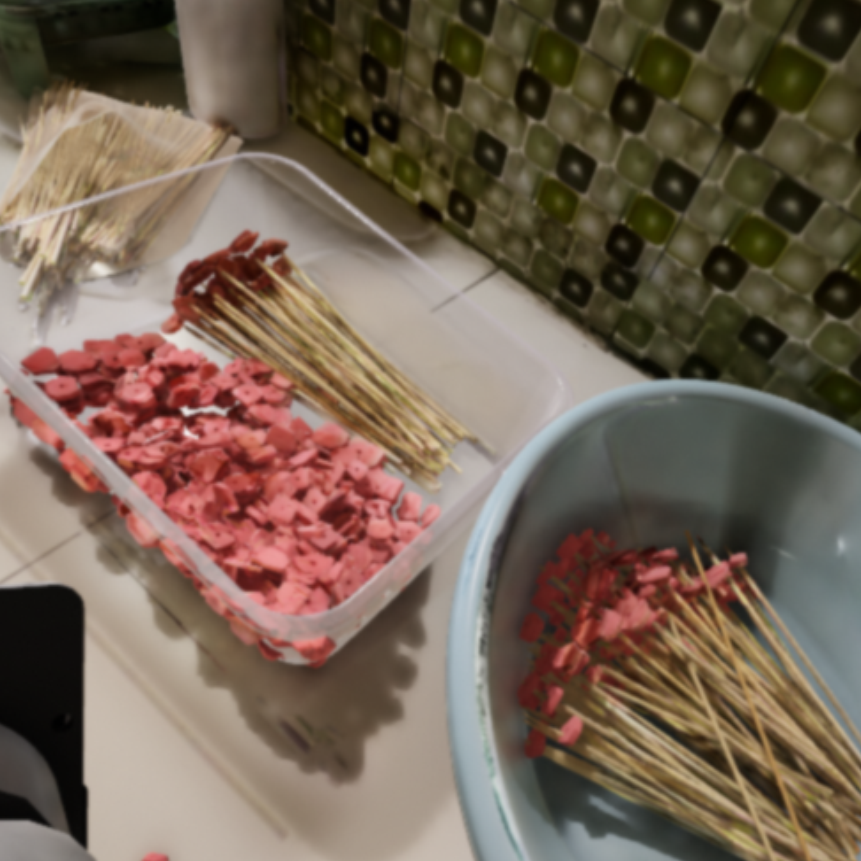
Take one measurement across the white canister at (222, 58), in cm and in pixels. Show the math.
Actual size ≈ 8.1 cm
Edges: (182, 60), (284, 56)
Apparent size = sqrt((284 - 182)^2 + (60 - 56)^2) = 102 px
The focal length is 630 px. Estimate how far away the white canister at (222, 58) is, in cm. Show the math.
Distance = focal length * actual size / apparent size = 630 * 8.1 / 102 = 50.0 cm
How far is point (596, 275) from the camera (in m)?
0.500
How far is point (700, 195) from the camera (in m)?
0.418
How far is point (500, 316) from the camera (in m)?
0.518
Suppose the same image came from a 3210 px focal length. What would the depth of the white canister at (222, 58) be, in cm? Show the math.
Distance = focal length * actual size / apparent size = 3210 * 8.1 / 102 = 254.9 cm
